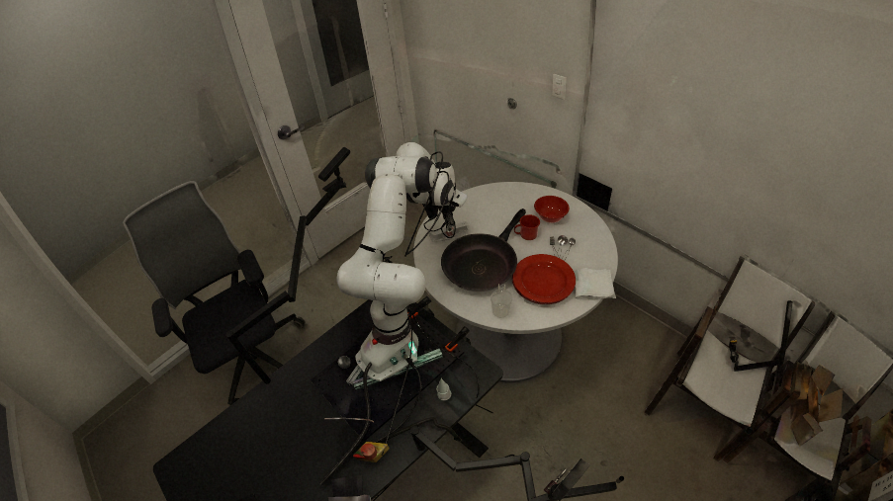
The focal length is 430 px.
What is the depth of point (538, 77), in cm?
201.1
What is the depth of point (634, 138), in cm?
179.4
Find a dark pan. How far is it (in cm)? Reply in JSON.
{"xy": [492, 264], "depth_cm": 178.7}
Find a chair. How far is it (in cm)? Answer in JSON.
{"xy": [759, 290], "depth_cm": 158.1}
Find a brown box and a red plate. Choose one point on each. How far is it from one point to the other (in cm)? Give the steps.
Brown box: pixel (822, 375), depth: about 125.9 cm
Red plate: pixel (532, 282), depth: about 168.6 cm
Difference in the image plane: about 137.7 cm
Depth difference = 168.6 - 125.9 = 42.7 cm
Distance = sqrt(difference in the image plane^2 + depth difference^2) = sqrt(137.7^2 + 42.7^2) = 144.2 cm
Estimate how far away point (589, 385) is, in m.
2.102
